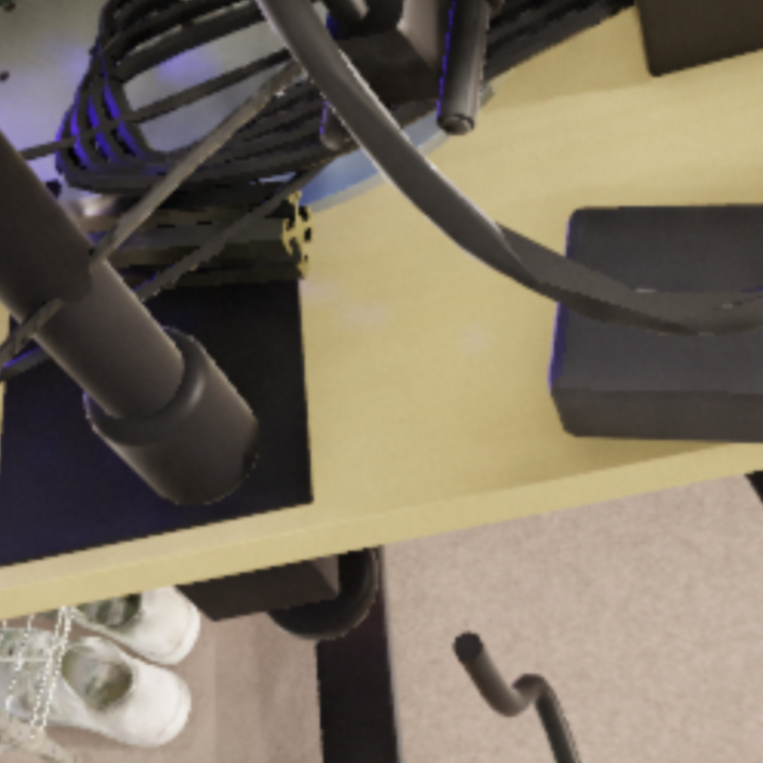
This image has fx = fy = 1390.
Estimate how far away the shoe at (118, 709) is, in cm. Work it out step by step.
True size ~ 9.3 cm
Endpoints: (112, 738), (130, 658)
Size in pixels = sqrt((130 - 112)**2 + (738 - 658)**2) = 82 px
Distance = focal length * true size / size in pixels = 1390 * 9.3 / 82 = 157.6 cm
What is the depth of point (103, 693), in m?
1.584
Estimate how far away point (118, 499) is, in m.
0.448
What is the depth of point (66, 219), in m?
0.344
